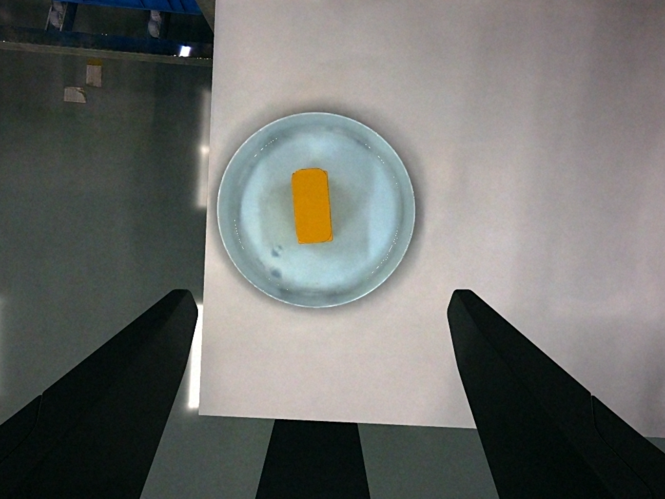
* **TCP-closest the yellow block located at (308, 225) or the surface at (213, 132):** the yellow block located at (308, 225)
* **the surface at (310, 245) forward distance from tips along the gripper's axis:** 19 cm
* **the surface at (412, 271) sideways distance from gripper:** 9 cm to the right
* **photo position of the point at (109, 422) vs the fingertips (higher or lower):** lower
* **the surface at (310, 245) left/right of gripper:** left
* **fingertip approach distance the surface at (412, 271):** 18 cm
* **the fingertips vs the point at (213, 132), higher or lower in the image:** lower
